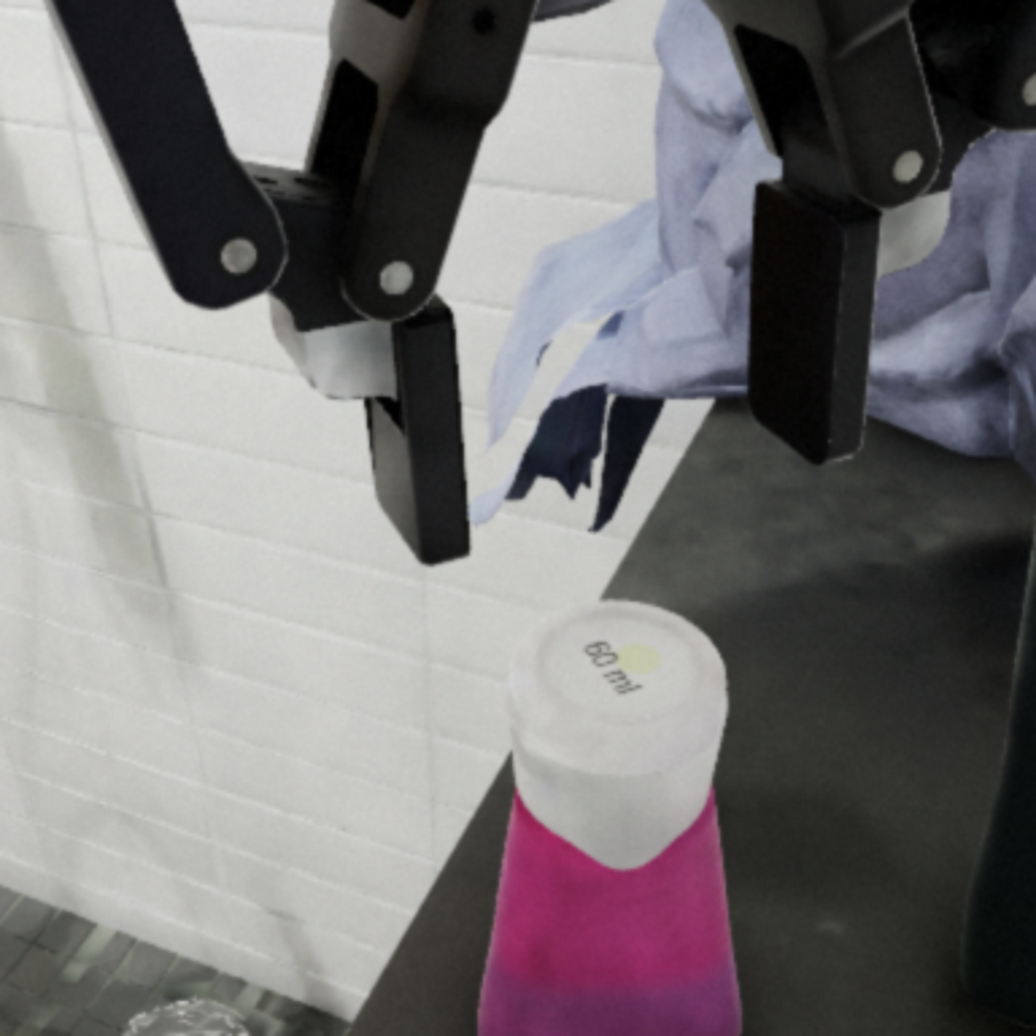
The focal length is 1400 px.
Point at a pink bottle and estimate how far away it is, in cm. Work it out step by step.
Pixel: (651, 945)
Edges: (504, 843), (720, 833)
Size in the image = sqrt((720 - 504)**2 + (843 - 833)**2) = 216 px
Actual size ~ 4.0 cm
Depth = focal length * actual size / size in the image = 1400 * 4.0 / 216 = 25.9 cm
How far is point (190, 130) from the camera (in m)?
0.148
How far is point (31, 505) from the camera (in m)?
1.118
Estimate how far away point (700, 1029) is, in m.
0.281
